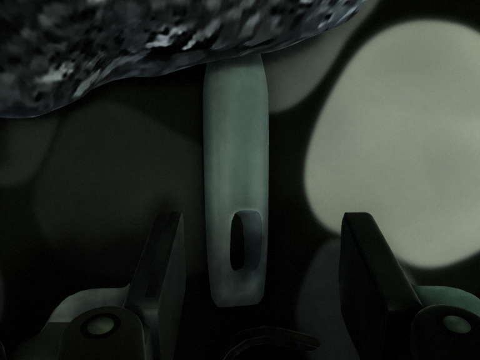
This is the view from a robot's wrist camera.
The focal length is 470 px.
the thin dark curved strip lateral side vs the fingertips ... left
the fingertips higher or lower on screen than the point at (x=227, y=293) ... higher
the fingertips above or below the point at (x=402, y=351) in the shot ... above
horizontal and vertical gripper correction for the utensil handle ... 0.1 inches left / 0.4 inches up
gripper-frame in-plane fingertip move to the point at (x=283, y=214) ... 0.4 inches right / 0.7 inches down
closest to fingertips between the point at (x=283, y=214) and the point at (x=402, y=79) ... the point at (x=283, y=214)
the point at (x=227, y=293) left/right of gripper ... left
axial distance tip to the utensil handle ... 2.0 inches
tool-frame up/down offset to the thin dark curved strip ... 1.9 inches down
